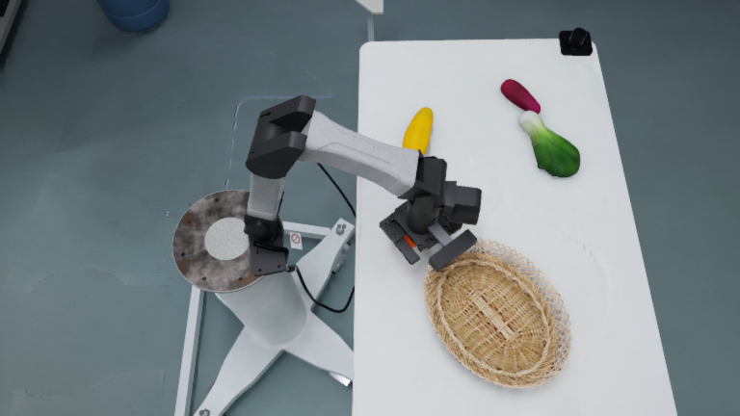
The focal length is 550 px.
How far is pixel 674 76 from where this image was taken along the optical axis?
7.476 ft

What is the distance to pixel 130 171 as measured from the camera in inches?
84.45

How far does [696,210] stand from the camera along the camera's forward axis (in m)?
2.01

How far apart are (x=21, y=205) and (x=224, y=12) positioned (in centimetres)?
116.7

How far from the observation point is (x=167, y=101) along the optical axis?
90.09 inches

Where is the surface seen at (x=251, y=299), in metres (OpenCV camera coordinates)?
(-0.276, 0.215, 1.298)

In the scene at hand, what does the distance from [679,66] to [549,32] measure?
546 mm

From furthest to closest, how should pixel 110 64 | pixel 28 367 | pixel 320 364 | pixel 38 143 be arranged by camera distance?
pixel 110 64
pixel 38 143
pixel 28 367
pixel 320 364

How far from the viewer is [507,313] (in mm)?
1091

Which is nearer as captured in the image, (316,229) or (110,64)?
(316,229)

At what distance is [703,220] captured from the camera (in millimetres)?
1996

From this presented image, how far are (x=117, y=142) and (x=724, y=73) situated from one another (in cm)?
248.0

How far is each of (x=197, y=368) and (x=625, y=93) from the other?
193.1 centimetres

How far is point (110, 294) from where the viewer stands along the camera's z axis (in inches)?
76.00

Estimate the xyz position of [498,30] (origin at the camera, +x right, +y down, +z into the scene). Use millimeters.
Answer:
(559, -773, 2411)

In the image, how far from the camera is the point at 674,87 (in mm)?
2255

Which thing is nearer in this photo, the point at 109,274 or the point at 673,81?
the point at 109,274
